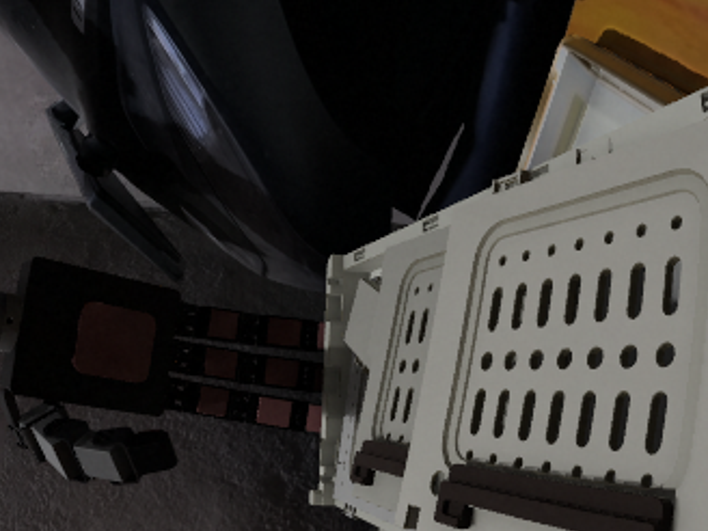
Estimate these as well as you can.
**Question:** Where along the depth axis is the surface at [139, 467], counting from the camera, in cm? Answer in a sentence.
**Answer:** The surface at [139, 467] lies at roughly 44.9 cm from the camera.

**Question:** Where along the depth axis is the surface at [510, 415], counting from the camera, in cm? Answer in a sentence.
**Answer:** The surface at [510, 415] lies at roughly 30.6 cm from the camera.

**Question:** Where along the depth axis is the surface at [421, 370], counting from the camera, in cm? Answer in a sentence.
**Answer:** The surface at [421, 370] lies at roughly 42.4 cm from the camera.

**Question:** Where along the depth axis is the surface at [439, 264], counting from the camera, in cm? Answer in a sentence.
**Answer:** The surface at [439, 264] lies at roughly 44.0 cm from the camera.

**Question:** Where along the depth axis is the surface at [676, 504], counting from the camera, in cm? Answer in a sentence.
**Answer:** The surface at [676, 504] lies at roughly 20.9 cm from the camera.

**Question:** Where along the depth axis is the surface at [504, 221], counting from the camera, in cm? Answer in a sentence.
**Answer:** The surface at [504, 221] lies at roughly 35.0 cm from the camera.

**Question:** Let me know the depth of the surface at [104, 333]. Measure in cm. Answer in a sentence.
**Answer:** The distance between the camera and the surface at [104, 333] comes out to 52.8 cm.

